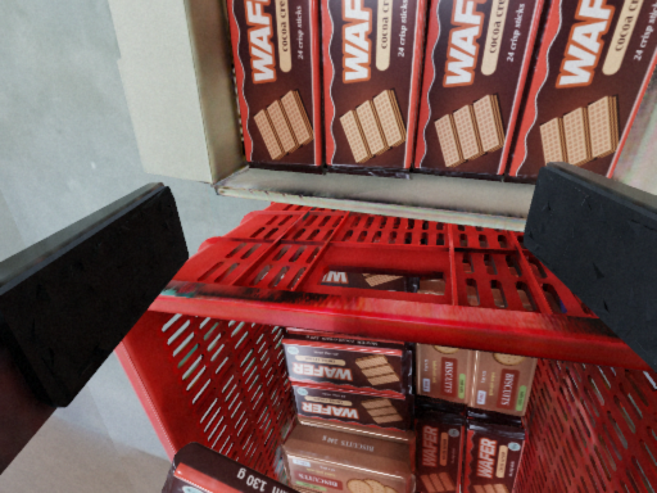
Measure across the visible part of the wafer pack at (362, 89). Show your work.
Real span: about 8.5 cm
Opposite edges: (323, 89), (418, 89)
Span in the image = 418 - 323 = 95 px
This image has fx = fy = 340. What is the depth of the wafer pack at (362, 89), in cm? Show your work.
Depth = focal length * real span / span in the image = 340 * 8.5 / 95 = 30.4 cm
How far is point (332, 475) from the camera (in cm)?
53.2
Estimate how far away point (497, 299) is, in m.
0.46
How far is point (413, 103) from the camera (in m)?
0.30
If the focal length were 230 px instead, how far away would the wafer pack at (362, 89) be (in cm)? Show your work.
Depth = focal length * real span / span in the image = 230 * 8.5 / 95 = 20.6 cm
